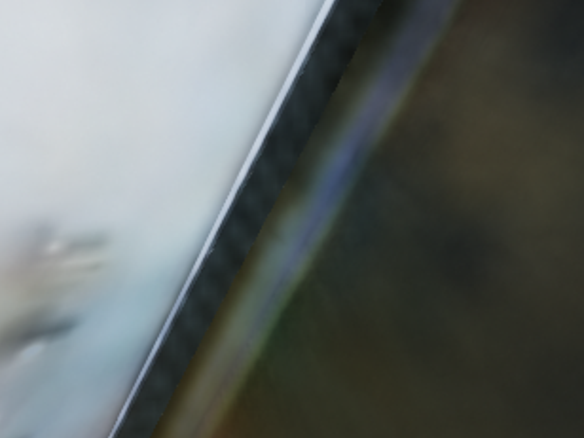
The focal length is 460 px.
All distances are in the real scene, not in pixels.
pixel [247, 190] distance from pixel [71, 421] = 0.482 metres.
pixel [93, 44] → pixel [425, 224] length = 0.524 metres.
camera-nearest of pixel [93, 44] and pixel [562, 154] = Pixel [93, 44].
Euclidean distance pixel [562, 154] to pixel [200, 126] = 0.478 metres.
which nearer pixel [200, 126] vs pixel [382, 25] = Pixel [200, 126].
